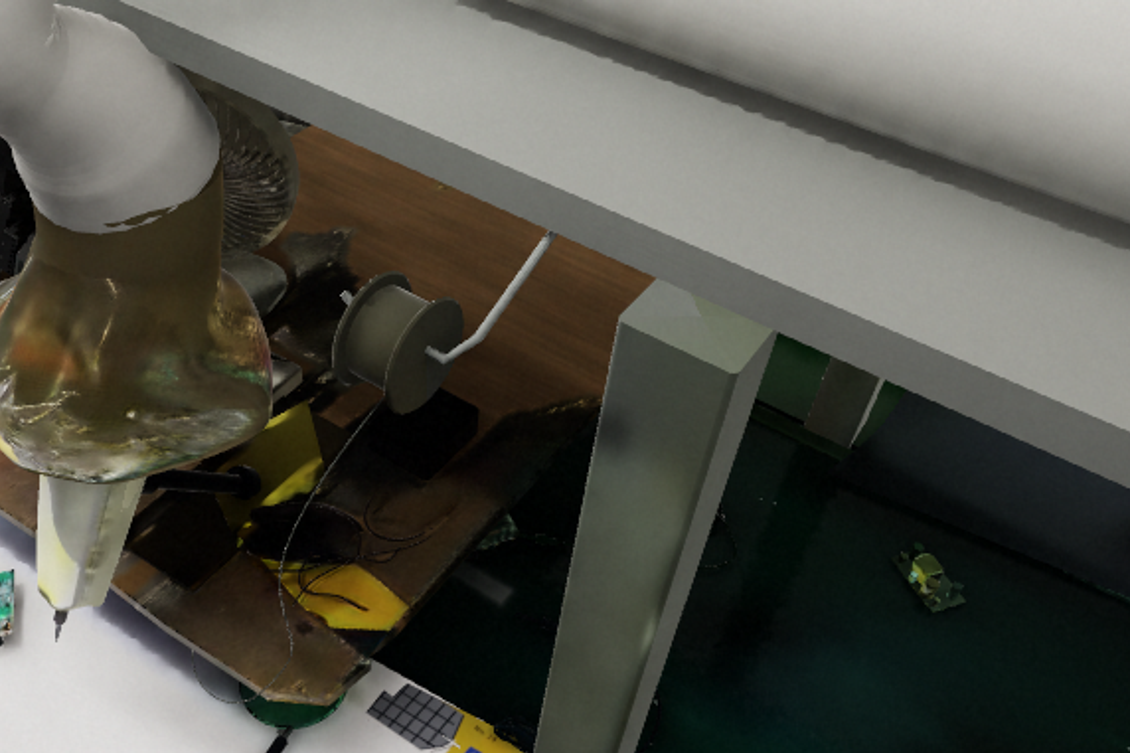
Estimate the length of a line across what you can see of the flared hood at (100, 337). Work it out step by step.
True size ~ 12.9 cm
Edge pixels: (69, 229), (141, 478)
Size in pixels = sqrt((141 - 69)**2 + (478 - 229)**2) = 259 px
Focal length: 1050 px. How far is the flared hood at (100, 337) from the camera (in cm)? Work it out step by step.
Depth = focal length * true size / size in pixels = 1050 * 12.9 / 259 = 52.3 cm
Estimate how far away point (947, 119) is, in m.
0.392
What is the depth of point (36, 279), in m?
0.548
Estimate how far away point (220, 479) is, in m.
0.739
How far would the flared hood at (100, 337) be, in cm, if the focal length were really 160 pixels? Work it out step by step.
Depth = focal length * true size / size in pixels = 160 * 12.9 / 259 = 8.0 cm
